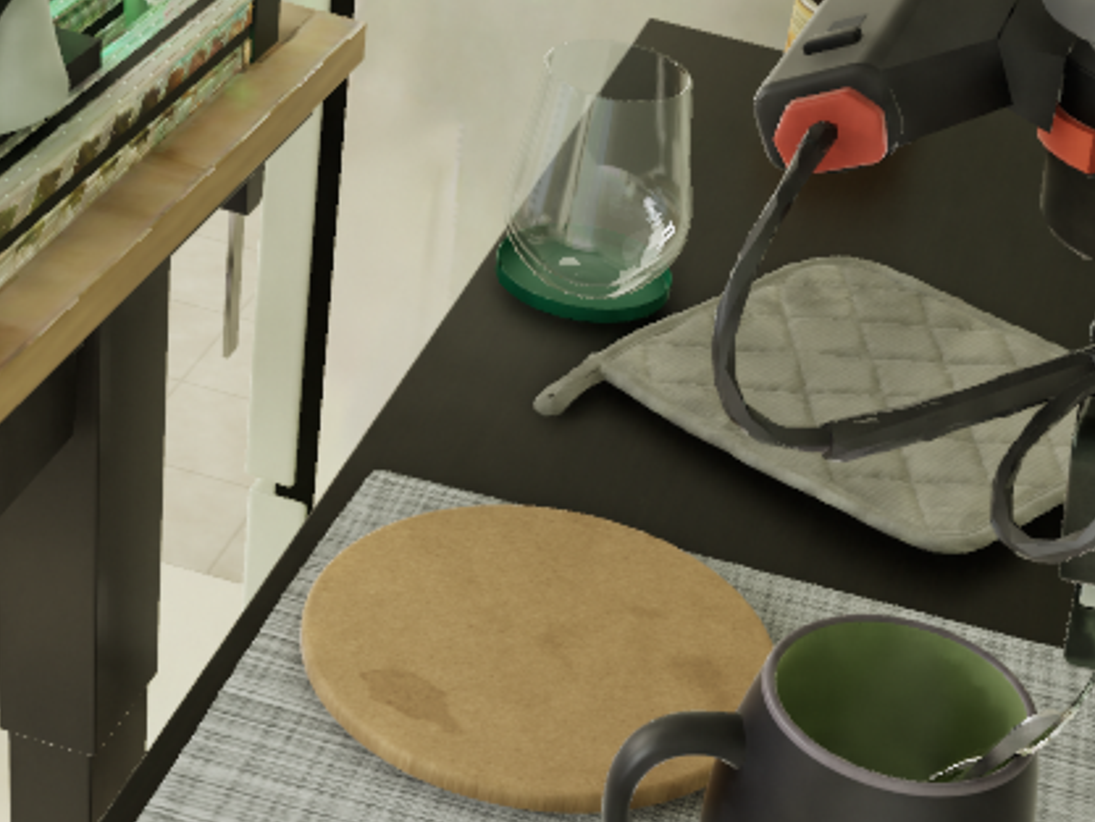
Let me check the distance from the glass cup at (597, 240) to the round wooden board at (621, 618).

0.253 m

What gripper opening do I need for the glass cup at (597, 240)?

0.085 m

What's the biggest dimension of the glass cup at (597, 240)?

0.122 m

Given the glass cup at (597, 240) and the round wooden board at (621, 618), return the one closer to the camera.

The round wooden board

